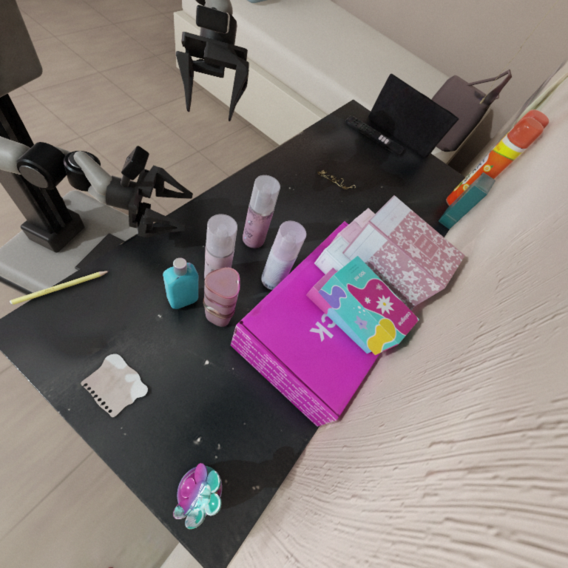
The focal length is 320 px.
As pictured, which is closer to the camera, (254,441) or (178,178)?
(254,441)

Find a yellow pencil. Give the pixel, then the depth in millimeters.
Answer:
(72,282), 585 millimeters

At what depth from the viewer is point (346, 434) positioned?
1.407 feet

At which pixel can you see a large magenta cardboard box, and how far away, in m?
[325,379], 0.513 m

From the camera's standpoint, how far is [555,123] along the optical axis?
2.387 ft

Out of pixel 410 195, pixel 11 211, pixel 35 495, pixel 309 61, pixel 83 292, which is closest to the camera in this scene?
pixel 83 292

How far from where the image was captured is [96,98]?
6.499ft

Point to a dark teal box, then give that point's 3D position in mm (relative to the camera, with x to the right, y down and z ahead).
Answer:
[466, 199], at (487, -226, 842)

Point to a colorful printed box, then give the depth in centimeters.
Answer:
(362,313), 48.1 centimeters

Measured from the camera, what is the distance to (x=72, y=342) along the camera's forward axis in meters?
0.545

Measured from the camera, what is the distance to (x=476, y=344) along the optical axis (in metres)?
0.301

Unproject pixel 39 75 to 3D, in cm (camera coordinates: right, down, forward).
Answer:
(-57.4, -49.0, 74.0)

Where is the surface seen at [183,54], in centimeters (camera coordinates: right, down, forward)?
(-15.5, -35.6, 48.9)

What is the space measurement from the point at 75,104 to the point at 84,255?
126.8 centimetres

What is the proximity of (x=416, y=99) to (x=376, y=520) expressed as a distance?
1129mm

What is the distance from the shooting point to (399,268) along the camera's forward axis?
508mm

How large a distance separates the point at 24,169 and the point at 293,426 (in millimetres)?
647

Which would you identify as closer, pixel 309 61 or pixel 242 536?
pixel 242 536

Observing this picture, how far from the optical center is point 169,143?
6.387 ft

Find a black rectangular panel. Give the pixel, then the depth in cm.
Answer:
(393, 112), 104.4 cm

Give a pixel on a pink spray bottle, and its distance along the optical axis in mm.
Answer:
(251, 234), 684 mm

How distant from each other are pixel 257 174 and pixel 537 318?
2.397ft

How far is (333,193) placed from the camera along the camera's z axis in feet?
2.896
